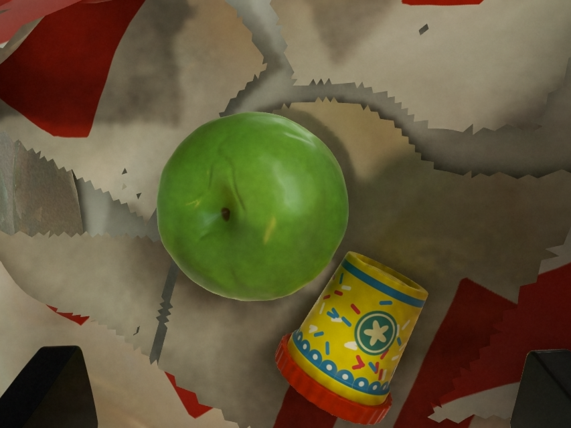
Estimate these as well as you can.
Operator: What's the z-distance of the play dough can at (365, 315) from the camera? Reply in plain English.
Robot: Somewhere near 6.2 in.
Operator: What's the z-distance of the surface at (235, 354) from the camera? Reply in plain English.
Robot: Somewhere near 8.9 in.
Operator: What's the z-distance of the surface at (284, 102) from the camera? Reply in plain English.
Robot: Somewhere near 8.4 in.
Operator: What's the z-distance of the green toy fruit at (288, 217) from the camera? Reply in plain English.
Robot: Somewhere near 5.5 in.
